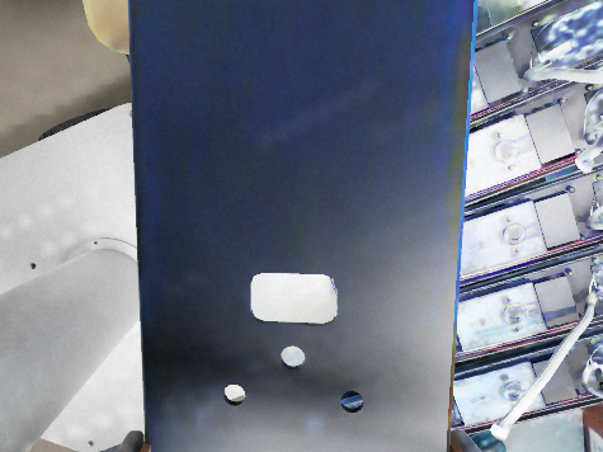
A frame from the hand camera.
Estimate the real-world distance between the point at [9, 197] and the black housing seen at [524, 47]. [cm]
83.6 cm.
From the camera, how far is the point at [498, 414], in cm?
53.8 cm.
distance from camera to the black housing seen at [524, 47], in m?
0.484 m.
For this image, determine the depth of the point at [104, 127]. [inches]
34.7 in.
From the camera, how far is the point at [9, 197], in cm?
88.6 cm.
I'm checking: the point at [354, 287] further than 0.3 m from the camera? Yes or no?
No.
